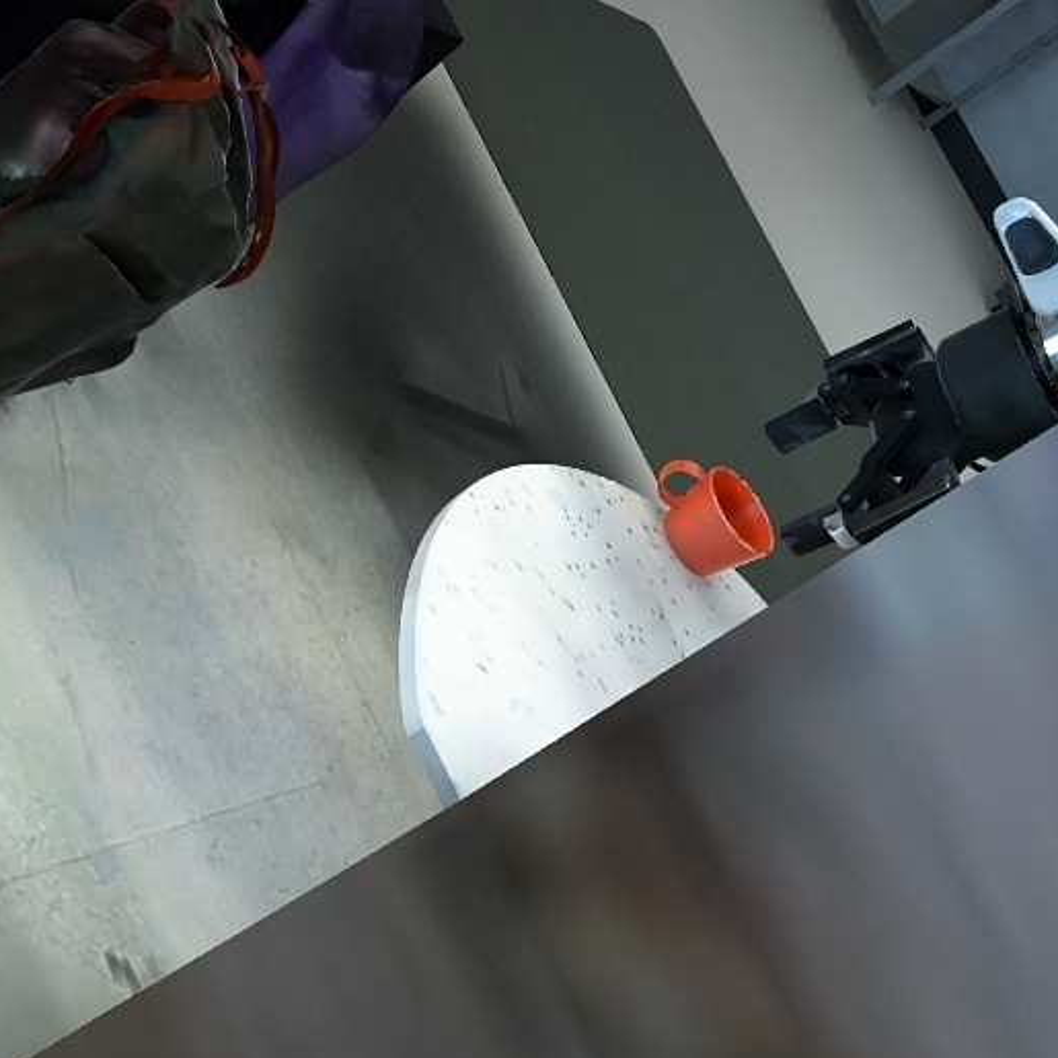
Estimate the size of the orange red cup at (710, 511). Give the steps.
Actual span ≈ 6.5 cm
Opposite edges: (691, 462), (732, 568)
Span in the image = √((732 - 691)² + (568 - 462)²) = 114 px
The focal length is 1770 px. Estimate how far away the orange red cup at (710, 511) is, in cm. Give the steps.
Depth = focal length · actual span / span in the image = 1770 · 6.5 / 114 = 100.9 cm
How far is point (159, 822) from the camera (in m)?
1.370
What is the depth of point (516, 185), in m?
2.500
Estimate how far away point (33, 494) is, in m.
1.436
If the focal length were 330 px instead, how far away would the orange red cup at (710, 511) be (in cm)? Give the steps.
Depth = focal length · actual span / span in the image = 330 · 6.5 / 114 = 18.8 cm
